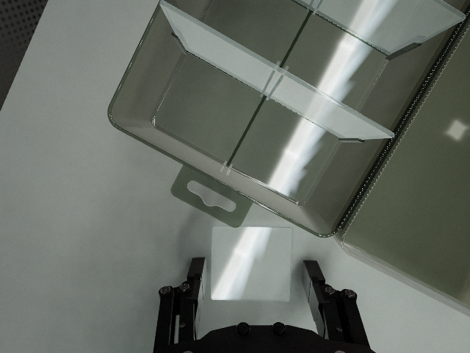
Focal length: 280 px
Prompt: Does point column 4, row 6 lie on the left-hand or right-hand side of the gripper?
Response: Left.

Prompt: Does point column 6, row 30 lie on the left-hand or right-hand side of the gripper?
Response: Left.

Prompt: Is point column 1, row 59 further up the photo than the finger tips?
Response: Yes.

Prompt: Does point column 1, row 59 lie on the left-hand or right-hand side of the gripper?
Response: Left.

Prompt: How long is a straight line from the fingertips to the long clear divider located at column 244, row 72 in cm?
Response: 11.7 cm.

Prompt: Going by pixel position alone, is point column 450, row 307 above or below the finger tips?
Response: Below.

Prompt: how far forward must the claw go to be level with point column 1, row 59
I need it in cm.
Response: 6.7 cm.

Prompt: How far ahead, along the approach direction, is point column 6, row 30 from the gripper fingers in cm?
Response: 7.0 cm.

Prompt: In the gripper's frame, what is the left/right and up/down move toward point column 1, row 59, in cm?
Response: 17.9 cm to the left, then 12.5 cm up.

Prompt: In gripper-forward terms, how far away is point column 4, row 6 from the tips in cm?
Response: 6.8 cm.

